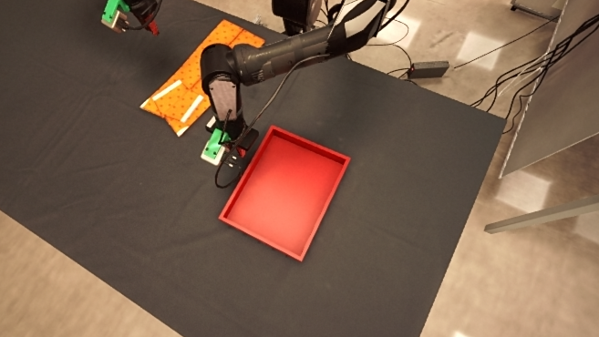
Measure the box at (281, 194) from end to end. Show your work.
Real span ≈ 28.9 cm
Opposite edges: (259, 240), (309, 141)
Apparent span = √((309 - 259)² + (240 - 141)²) = 111 px
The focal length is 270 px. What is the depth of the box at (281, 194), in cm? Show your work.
Distance from the camera = focal length · real span / apparent span = 270 · 28.9 / 111 = 70.3 cm
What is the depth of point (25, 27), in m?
0.968
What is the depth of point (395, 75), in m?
1.829
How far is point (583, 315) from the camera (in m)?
1.346
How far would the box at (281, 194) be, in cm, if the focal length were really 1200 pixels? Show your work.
Distance from the camera = focal length · real span / apparent span = 1200 · 28.9 / 111 = 312.4 cm
